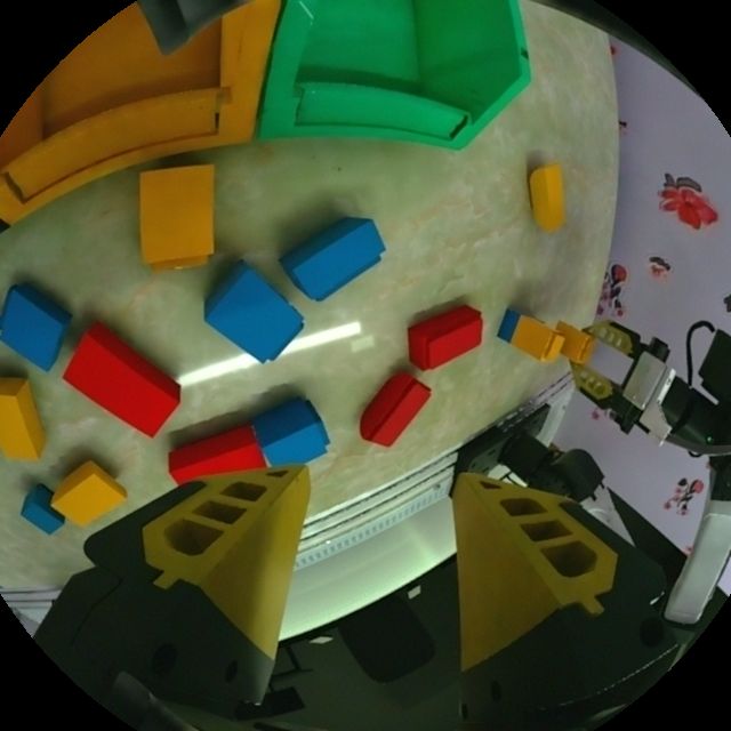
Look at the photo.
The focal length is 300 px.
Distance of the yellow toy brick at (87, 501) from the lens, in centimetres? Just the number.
12.3
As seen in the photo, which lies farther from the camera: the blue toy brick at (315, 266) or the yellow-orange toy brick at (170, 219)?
blue toy brick
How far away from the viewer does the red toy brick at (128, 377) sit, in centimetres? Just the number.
11.5
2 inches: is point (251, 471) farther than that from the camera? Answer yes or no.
Yes
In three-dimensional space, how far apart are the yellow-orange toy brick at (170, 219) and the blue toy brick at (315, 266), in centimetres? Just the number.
7.0
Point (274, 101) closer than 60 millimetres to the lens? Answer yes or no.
No
